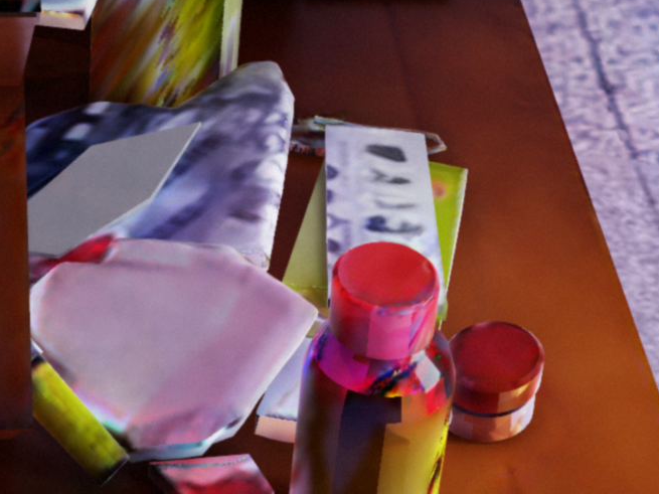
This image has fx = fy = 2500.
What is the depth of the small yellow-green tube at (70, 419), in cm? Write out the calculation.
Actual size ≈ 1.3 cm
Opposite edges: (52, 435), (86, 406)
Size in the image = sqrt((86 - 52)^2 + (435 - 406)^2) = 45 px
Distance from the camera = focal length * actual size / size in the image = 2500 * 1.3 / 45 = 72.2 cm
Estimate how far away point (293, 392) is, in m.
0.743
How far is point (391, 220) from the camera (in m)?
0.808
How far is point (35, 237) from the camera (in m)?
0.777
